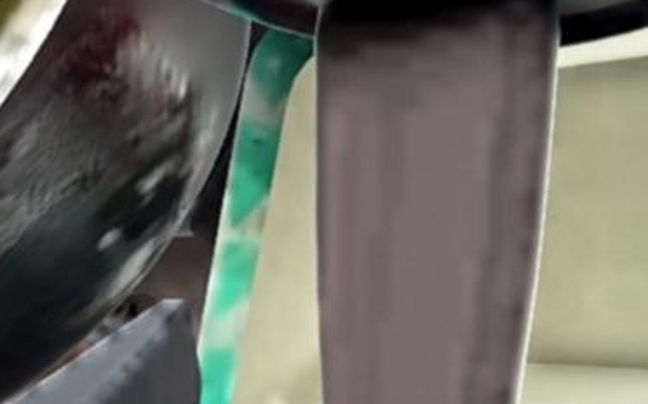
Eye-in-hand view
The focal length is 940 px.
Measured from the camera, the spot at column 429, row 159 is 11.7 cm away.
Along the camera's viewing axis, the spot at column 37, row 192 is 15.6 cm out.
From the camera's viewpoint, the farther of the spot at column 485, row 366 and the spot at column 136, row 241 is the spot at column 136, row 241.
